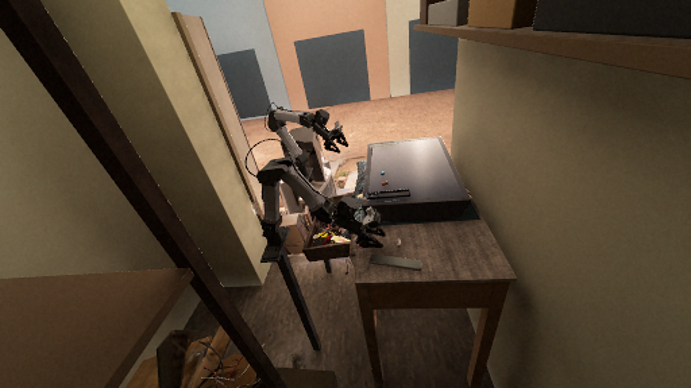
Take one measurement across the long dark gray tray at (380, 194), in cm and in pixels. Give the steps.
True size ~ 20.3 cm
Edge pixels: (365, 196), (409, 192)
Size in the image = sqrt((409 - 365)**2 + (196 - 192)**2) = 44 px
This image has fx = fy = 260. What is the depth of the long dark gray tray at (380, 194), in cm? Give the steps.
Distance = focal length * true size / size in the image = 260 * 20.3 / 44 = 120.0 cm
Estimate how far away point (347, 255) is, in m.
1.275
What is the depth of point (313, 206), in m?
0.967
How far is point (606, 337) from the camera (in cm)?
61.4
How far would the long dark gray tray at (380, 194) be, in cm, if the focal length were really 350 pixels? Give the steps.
Distance = focal length * true size / size in the image = 350 * 20.3 / 44 = 161.5 cm
